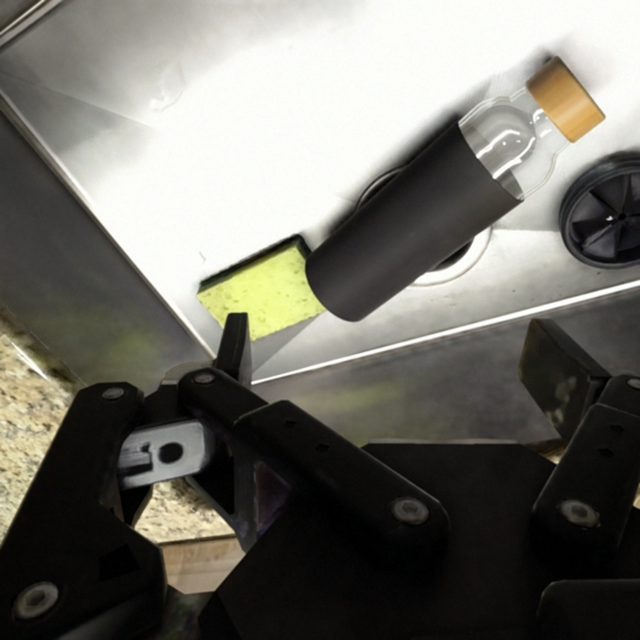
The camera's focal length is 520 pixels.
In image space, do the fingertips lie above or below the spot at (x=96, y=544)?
above

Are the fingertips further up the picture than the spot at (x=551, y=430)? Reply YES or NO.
YES

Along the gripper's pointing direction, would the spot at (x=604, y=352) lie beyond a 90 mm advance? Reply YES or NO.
YES

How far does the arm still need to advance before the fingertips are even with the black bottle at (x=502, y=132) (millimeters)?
174 mm

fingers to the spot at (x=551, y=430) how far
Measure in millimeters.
259 mm

